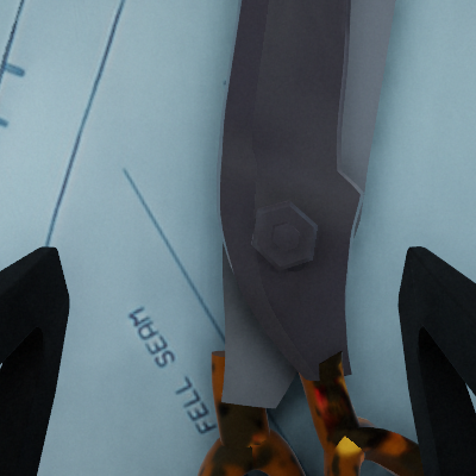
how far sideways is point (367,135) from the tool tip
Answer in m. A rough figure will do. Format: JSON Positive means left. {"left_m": -0.03}
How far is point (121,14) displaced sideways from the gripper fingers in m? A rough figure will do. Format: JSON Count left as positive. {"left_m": 0.03}
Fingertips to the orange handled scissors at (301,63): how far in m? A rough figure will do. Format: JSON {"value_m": 0.05}
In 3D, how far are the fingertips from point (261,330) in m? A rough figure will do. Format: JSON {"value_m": 0.03}
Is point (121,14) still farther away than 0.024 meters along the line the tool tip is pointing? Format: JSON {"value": true}
